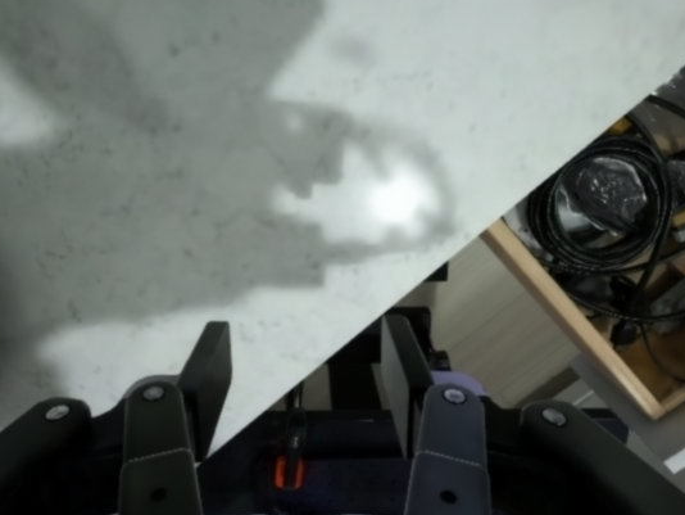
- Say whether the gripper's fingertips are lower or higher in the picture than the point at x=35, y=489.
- Higher.
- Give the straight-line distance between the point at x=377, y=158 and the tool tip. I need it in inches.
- About 5.8 inches.
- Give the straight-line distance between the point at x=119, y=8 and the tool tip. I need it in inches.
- About 8.6 inches.
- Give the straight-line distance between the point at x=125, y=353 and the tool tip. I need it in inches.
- About 8.2 inches.
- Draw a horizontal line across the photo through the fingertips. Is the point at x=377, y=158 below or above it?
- Above.
